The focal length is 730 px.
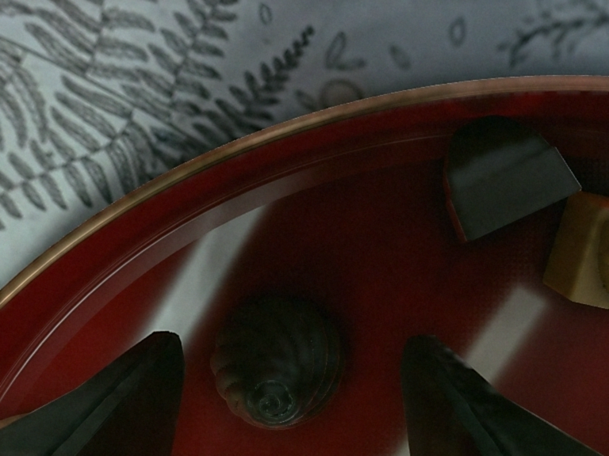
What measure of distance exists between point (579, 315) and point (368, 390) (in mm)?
50

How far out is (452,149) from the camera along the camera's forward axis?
0.14m

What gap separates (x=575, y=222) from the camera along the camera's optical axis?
149 millimetres

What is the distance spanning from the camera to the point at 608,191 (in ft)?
0.51

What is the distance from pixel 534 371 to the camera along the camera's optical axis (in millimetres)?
164

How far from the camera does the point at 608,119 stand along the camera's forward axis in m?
0.15

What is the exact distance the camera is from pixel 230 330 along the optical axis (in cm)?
15.5

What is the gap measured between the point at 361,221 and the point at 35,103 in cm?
7.4

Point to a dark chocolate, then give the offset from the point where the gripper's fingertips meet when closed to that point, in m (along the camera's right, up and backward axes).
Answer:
(267, 359), offset (-0.005, -0.008, -0.004)

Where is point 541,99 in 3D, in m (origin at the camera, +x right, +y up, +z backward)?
(0.043, 0.023, -0.132)

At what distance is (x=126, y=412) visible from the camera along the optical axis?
106 mm

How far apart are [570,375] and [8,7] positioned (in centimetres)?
14.6

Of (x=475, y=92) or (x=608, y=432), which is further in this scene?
(x=608, y=432)

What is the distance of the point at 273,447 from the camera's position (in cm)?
16.9

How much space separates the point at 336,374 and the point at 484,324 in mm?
35

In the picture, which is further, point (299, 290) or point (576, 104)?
point (299, 290)

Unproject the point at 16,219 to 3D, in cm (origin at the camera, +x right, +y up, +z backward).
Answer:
(-6.4, 0.2, -16.1)
